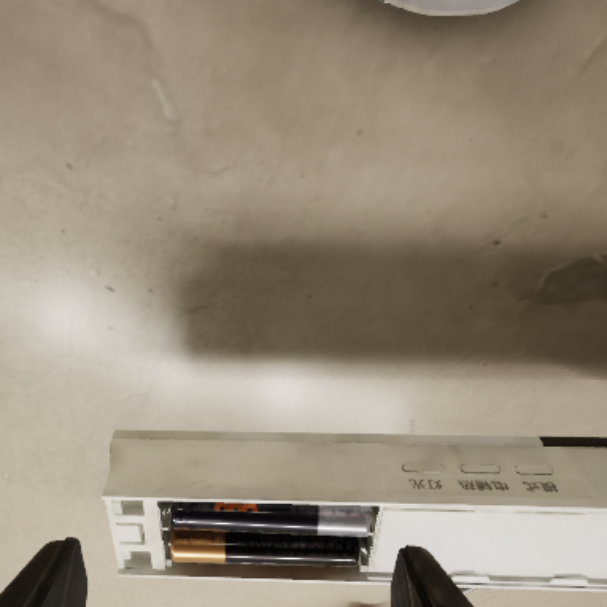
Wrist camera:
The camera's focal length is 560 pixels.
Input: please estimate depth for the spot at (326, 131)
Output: 5.3 inches.
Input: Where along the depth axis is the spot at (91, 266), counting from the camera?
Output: 5.7 inches.
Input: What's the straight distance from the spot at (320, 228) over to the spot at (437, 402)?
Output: 2.7 inches.
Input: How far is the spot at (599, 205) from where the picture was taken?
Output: 5.9 inches.
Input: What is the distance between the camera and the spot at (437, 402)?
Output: 6.9 inches.
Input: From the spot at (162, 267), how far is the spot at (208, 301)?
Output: 0.6 inches.
